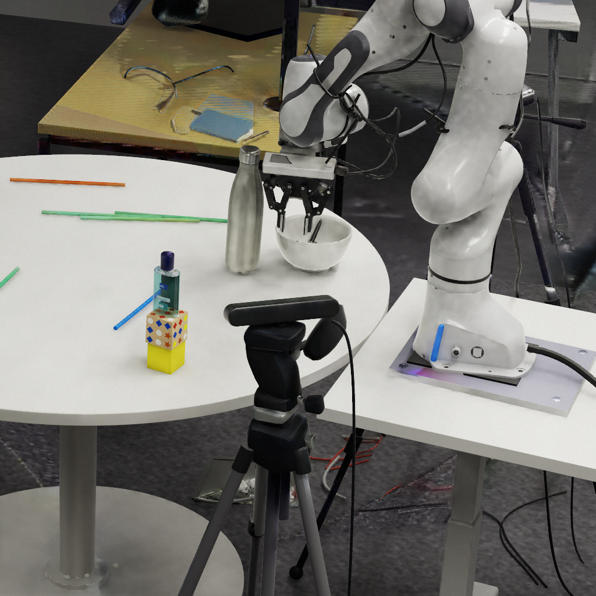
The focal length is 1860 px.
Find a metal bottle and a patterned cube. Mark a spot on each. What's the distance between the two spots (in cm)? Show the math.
Metal bottle: pixel (238, 253), depth: about 363.9 cm
Patterned cube: pixel (176, 329), depth: about 323.4 cm
Gap across the image: about 17.2 cm
Depth gap = 363.9 - 323.4 = 40.5 cm
Straight-line distance = sqrt(gap across the image^2 + depth gap^2) = sqrt(17.2^2 + 40.5^2) = 44.0 cm
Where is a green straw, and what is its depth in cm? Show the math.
Pixel: (178, 219)
Edge pixels: (80, 217), (199, 220)
Span in pixels = sqrt((199 - 80)^2 + (220 - 217)^2) = 119 px
Real span: about 24.7 cm
Distance = focal length * real span / span in pixels = 1860 * 24.7 / 119 = 386.1 cm
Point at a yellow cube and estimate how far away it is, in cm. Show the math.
Pixel: (155, 361)
Edge pixels: (147, 357), (184, 357)
Span in pixels = 184 - 147 = 37 px
Real span: about 6.7 cm
Distance = focal length * real span / span in pixels = 1860 * 6.7 / 37 = 336.8 cm
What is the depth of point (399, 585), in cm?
401.9
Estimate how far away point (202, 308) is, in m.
3.513
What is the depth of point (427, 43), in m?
3.266
